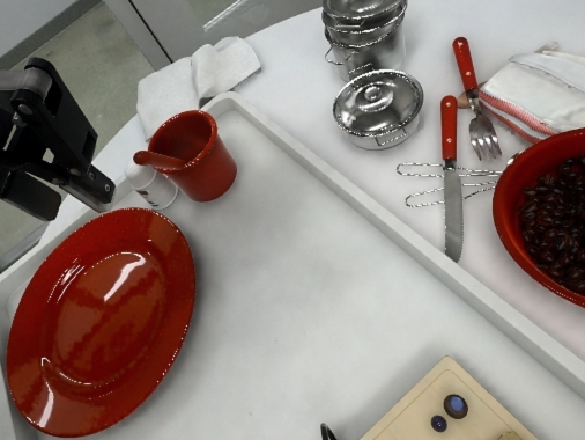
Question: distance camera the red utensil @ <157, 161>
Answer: 370 millimetres.

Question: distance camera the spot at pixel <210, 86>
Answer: 581 millimetres.

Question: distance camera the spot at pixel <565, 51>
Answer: 459 millimetres.

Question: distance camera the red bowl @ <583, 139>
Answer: 354 millimetres.

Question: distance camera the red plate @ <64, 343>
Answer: 466 millimetres.

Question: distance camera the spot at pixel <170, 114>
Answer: 582 millimetres.

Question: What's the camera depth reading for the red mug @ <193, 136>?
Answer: 504 millimetres.

